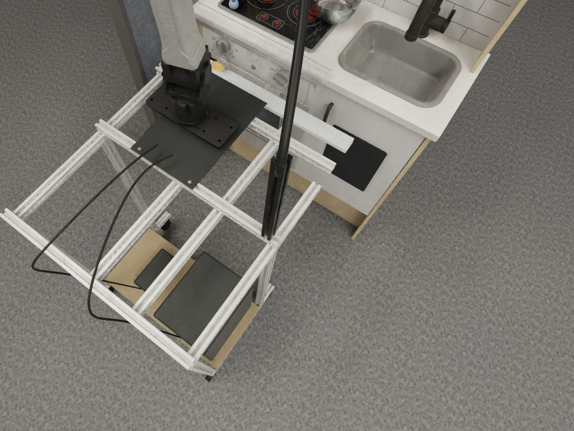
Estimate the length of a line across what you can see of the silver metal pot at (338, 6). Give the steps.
Physical size: about 11.4 cm
Edge pixels: (311, 0), (361, 0)
Apparent size = 361 - 311 = 50 px
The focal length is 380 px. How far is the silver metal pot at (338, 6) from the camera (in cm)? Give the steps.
Distance from the camera = focal length * physical size / apparent size = 380 * 11.4 / 50 = 86.6 cm
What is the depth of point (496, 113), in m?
1.58
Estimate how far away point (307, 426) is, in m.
1.13
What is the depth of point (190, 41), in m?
0.62
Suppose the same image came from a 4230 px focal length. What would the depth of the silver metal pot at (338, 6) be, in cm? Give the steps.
Distance from the camera = focal length * physical size / apparent size = 4230 * 11.4 / 50 = 964.4 cm
